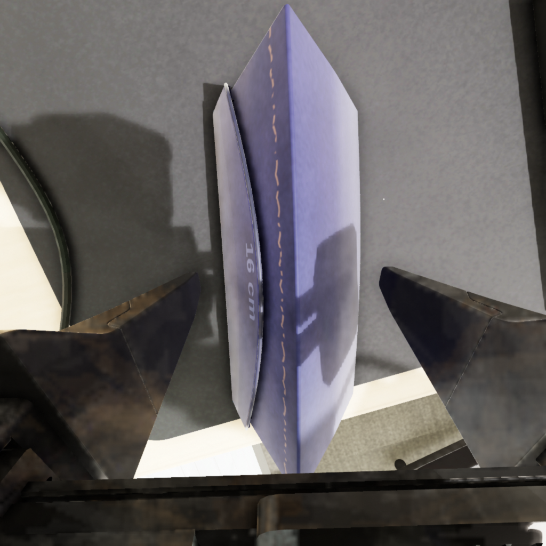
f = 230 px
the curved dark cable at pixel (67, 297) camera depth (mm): 129
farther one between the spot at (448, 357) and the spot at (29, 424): spot at (448, 357)
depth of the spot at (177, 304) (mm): 88
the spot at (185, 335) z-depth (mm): 95
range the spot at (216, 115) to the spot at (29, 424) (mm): 125
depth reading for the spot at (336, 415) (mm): 116
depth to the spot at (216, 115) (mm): 111
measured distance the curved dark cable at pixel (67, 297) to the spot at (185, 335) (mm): 86
